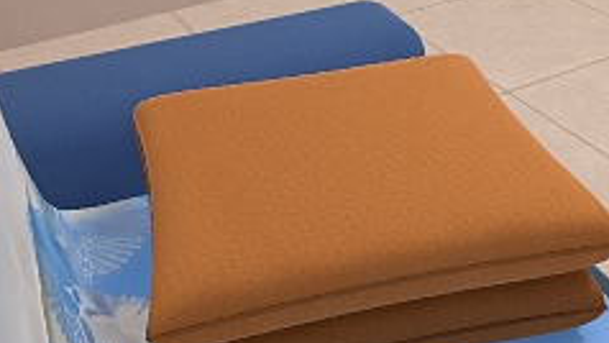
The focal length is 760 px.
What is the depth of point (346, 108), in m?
0.959
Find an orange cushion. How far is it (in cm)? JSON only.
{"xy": [354, 218], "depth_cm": 78.1}
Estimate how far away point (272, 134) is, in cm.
91.6
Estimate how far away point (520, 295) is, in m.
0.843
